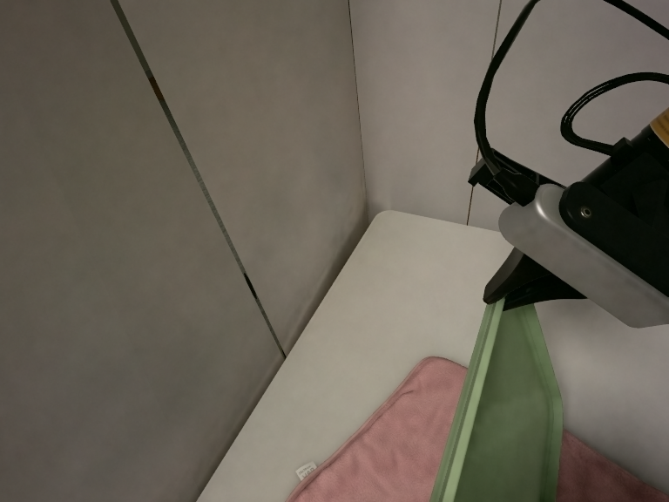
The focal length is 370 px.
1. Looking at this photo, what's the depth of the spot at pixel [68, 150]? [m] Roughly is fine.
Looks like 0.26 m.
2. how far away is the spot at pixel [224, 288] from the camera in this shot
[m] Roughly is fine.
The spot at pixel [224, 288] sits about 0.46 m away.
3. Camera distance of the spot at pixel [543, 382]? [m] Roughly is fine.
0.41 m, roughly.
